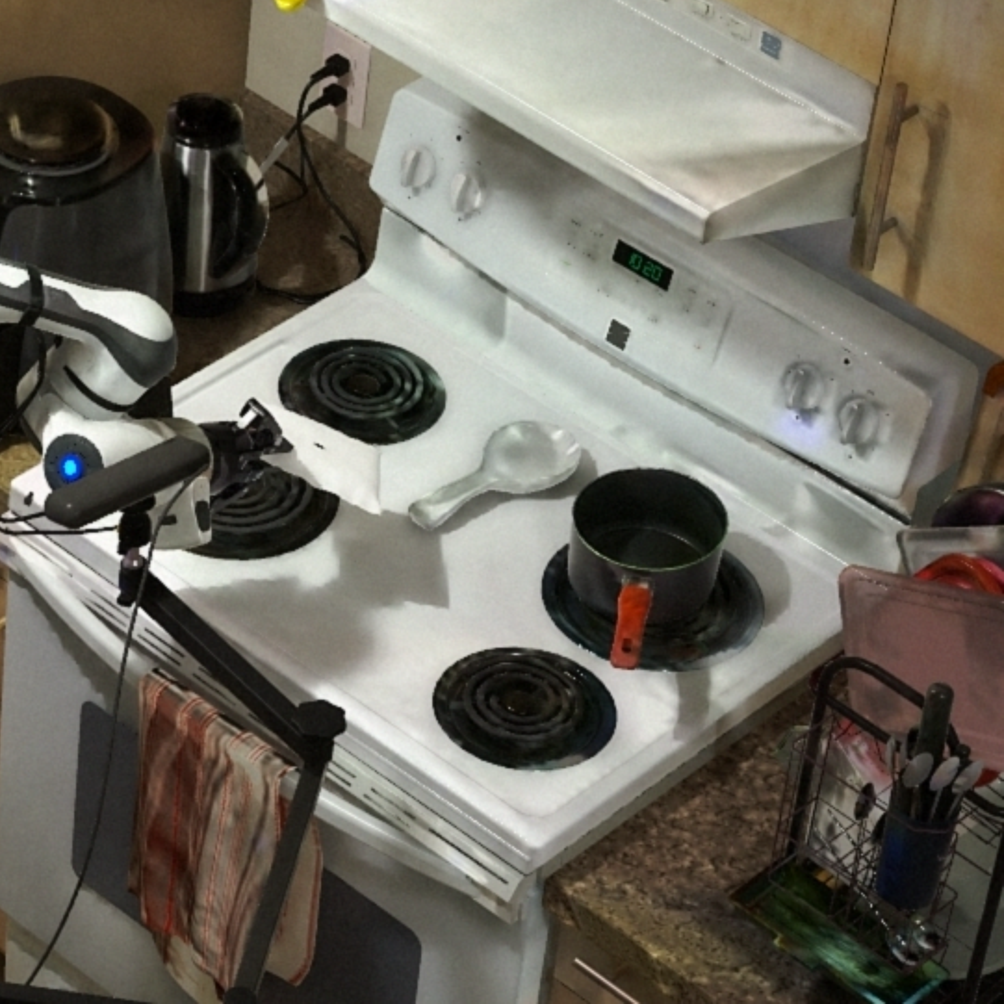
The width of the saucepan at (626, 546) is 19 centimetres.
